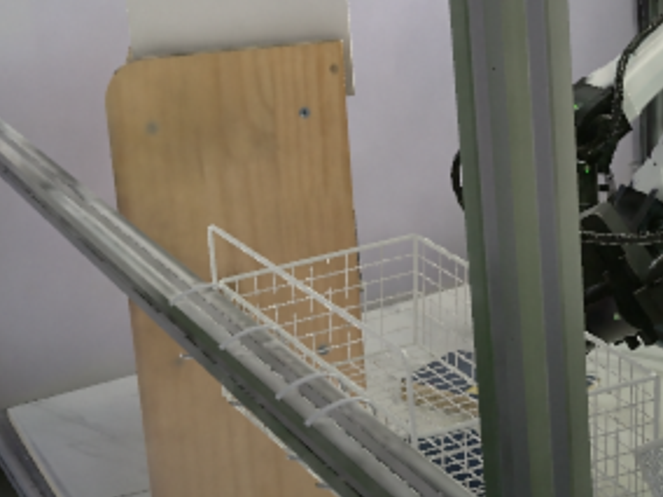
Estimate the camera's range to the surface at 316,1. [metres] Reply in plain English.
From where the picture was taken, the surface at 316,1 is about 1.172m away.

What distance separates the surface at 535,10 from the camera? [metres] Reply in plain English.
The scene depth at the surface at 535,10 is 0.489m.

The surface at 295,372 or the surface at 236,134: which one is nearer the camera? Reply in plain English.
Of the surface at 295,372 and the surface at 236,134, the camera is closer to the surface at 295,372.

